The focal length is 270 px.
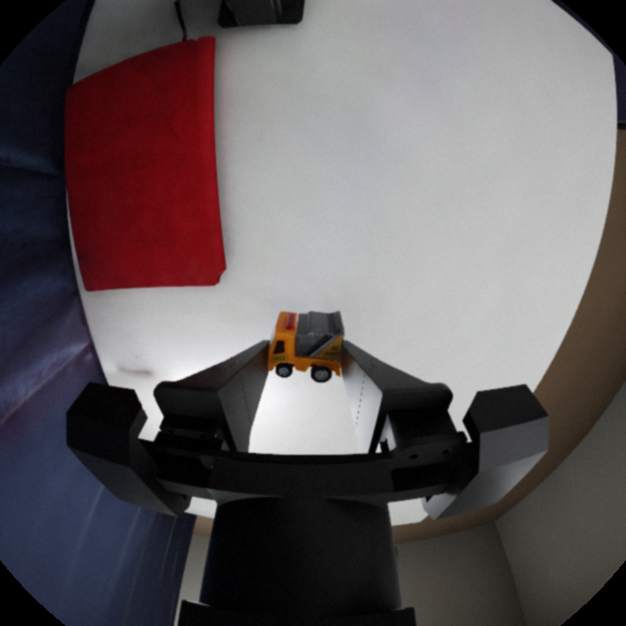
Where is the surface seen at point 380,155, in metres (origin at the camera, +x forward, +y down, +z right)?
(0.179, -0.118, 0.050)

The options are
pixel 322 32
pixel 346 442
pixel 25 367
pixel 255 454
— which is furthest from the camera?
pixel 346 442

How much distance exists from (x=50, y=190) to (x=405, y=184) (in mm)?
364

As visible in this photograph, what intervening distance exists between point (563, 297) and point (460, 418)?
208 mm

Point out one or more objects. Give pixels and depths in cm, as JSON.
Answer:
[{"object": "red notebook", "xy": [149, 136], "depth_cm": 15.4}]

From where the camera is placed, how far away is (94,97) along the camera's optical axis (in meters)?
0.13

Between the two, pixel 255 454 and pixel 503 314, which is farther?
pixel 503 314

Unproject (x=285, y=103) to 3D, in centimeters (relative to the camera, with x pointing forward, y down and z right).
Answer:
(16.0, -15.4, -2.0)

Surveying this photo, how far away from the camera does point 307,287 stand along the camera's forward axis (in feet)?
0.75

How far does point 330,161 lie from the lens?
18.2 centimetres

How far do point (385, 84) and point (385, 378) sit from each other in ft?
0.67

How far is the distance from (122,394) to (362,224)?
0.629ft

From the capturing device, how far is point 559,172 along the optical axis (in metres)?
0.17

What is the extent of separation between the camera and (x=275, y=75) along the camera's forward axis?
0.15 meters

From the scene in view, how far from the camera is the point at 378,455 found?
79 millimetres

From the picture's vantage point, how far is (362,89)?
0.505ft

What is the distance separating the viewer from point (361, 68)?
145 mm

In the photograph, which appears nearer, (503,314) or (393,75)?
(393,75)
